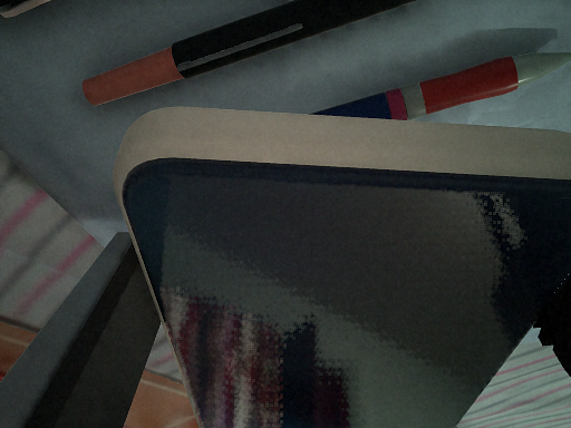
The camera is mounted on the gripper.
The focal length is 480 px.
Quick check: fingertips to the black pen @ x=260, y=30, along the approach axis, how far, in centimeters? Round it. 5
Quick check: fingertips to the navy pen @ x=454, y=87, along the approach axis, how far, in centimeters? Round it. 6
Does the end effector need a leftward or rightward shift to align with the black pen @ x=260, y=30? left
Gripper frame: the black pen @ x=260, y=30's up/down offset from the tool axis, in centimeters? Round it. 4 up
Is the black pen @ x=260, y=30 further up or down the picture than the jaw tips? up
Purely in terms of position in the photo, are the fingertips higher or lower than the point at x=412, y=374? higher
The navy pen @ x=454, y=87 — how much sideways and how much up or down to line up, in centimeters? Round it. 4 to the right, 2 up
